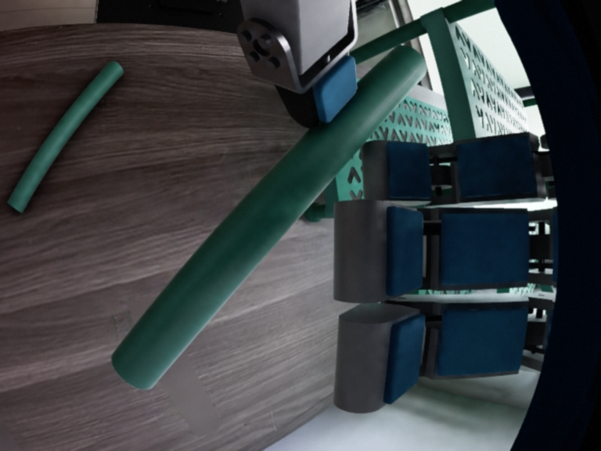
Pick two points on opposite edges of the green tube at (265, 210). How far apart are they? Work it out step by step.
Real span ≈ 1.9 cm
Endpoints: (246, 194), (287, 230)
Apparent span = sqrt((287 - 246)^2 + (230 - 194)^2) = 55 px
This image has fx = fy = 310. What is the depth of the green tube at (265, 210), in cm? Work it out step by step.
Depth = focal length * real span / apparent span = 310 * 1.9 / 55 = 10.7 cm
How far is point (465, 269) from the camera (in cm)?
8.5
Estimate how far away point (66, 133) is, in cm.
22.9
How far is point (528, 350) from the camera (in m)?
0.087
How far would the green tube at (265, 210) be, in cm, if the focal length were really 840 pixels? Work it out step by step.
Depth = focal length * real span / apparent span = 840 * 1.9 / 55 = 29.0 cm
